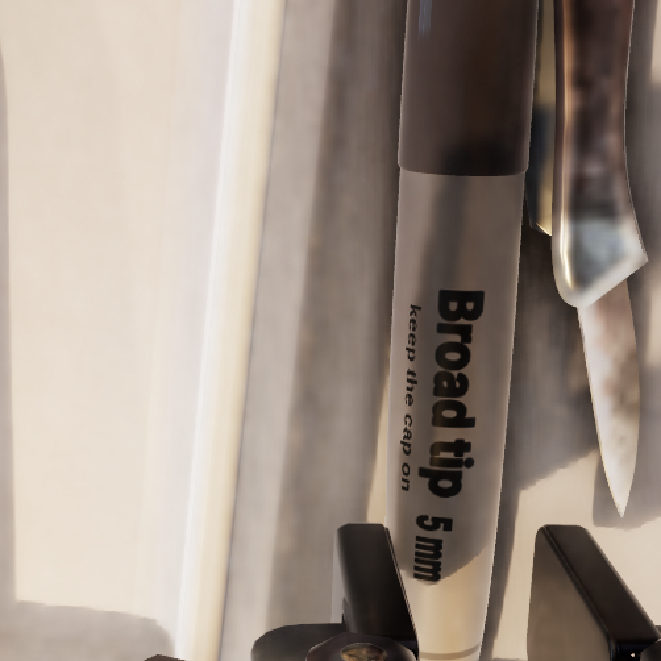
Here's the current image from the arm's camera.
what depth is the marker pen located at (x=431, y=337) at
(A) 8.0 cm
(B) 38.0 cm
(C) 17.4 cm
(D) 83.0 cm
(C) 17.4 cm
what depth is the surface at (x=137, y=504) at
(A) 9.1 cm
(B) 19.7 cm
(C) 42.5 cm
(B) 19.7 cm
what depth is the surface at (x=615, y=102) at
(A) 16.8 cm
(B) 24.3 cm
(A) 16.8 cm
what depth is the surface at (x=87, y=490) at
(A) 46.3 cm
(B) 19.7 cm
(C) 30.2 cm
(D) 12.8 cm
(B) 19.7 cm
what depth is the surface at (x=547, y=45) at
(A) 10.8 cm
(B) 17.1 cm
(B) 17.1 cm
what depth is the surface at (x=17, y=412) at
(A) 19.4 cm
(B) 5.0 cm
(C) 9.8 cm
(A) 19.4 cm
